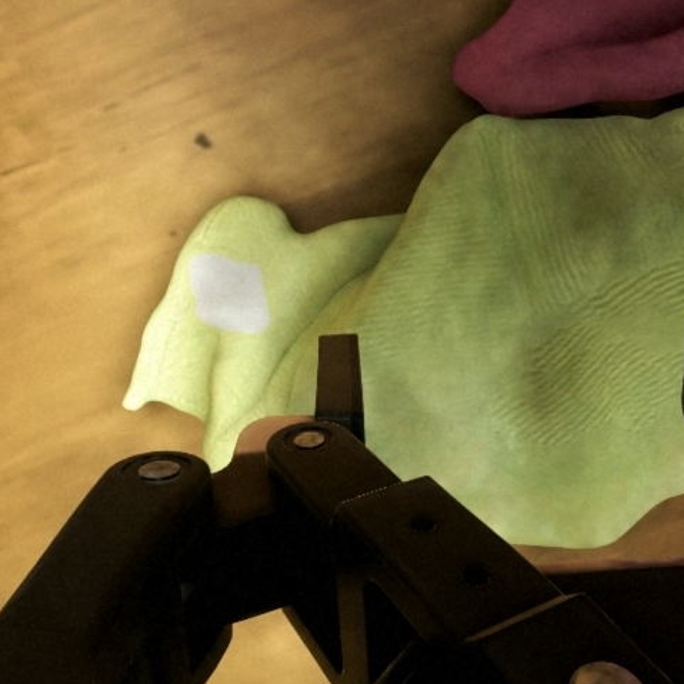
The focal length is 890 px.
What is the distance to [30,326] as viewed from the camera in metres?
0.265

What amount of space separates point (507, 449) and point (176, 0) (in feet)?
0.473

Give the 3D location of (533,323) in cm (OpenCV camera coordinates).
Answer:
(4.7, -0.5, 21.6)

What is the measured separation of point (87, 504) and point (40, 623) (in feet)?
0.065

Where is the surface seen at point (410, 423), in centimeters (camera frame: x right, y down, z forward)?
(1.6, 1.9, 20.8)

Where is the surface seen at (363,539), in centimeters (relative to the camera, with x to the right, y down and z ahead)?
(0.2, 2.0, 9.1)

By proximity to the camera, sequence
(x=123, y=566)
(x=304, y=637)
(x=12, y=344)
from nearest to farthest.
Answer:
(x=123, y=566), (x=304, y=637), (x=12, y=344)

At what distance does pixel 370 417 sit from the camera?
0.668ft

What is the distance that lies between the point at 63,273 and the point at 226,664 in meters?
0.144

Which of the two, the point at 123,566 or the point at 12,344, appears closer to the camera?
the point at 123,566

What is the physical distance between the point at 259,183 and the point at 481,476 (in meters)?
0.100

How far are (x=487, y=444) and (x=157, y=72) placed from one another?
131mm

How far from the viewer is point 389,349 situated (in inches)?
8.13

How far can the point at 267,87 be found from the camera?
239 mm

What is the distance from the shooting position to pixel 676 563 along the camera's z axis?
9.4cm

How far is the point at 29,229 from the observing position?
25.5cm

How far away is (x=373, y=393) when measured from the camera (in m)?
0.205

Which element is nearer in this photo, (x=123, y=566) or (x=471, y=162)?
(x=123, y=566)

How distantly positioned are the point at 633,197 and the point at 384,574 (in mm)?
145

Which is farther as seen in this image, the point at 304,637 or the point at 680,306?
the point at 680,306

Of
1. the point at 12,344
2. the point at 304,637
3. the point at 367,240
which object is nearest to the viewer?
the point at 304,637

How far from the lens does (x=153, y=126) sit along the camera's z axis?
0.244 metres

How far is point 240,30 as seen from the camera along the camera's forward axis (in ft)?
0.768
